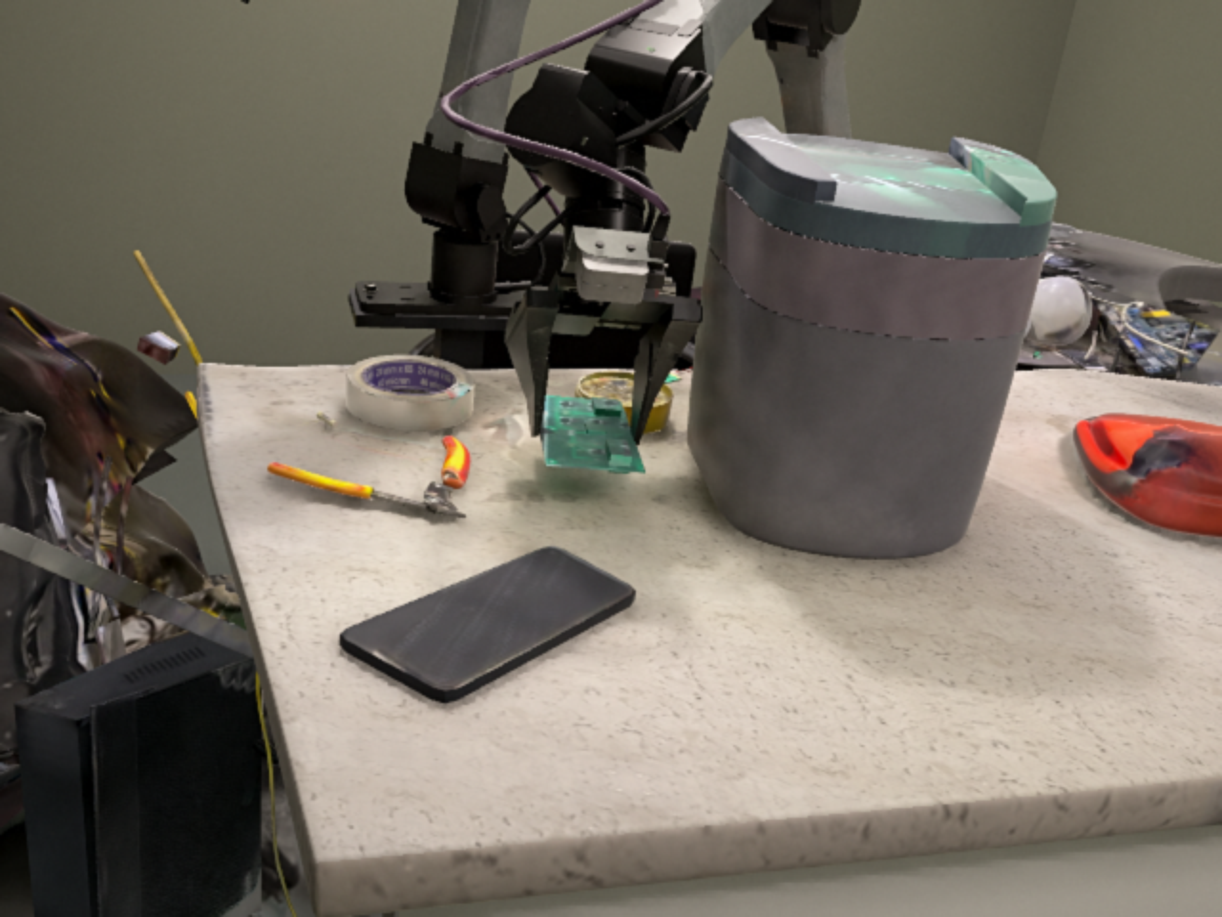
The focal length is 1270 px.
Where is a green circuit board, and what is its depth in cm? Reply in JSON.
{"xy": [583, 425], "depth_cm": 93.7}
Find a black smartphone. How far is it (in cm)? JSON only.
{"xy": [499, 629], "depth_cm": 72.9}
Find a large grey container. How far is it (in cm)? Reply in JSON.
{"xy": [850, 453], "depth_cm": 83.8}
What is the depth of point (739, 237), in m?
0.87
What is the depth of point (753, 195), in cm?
84.5
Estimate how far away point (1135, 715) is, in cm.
74.1
